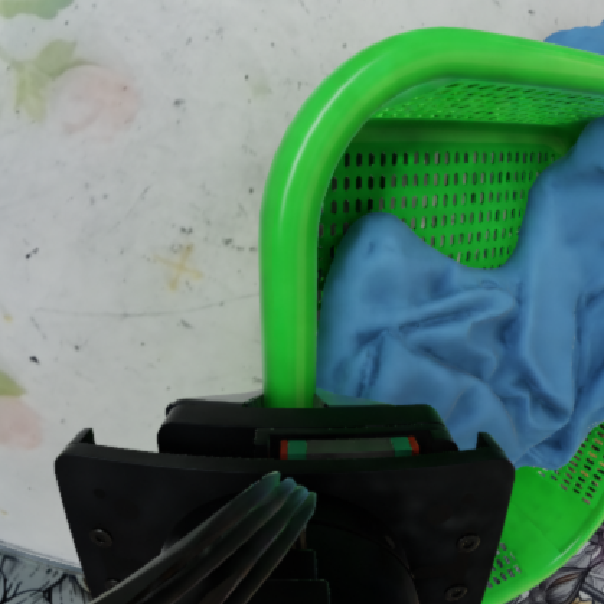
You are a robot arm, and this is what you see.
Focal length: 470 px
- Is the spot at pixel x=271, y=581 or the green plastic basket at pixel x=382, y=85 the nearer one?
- the spot at pixel x=271, y=581
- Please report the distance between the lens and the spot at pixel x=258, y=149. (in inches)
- 8.5in
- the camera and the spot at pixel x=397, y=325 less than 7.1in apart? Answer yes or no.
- no
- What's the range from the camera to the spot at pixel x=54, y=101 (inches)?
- 7.0in
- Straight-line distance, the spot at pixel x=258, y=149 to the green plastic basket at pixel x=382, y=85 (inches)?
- 4.1in
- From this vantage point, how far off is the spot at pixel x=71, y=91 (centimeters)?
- 17.8cm
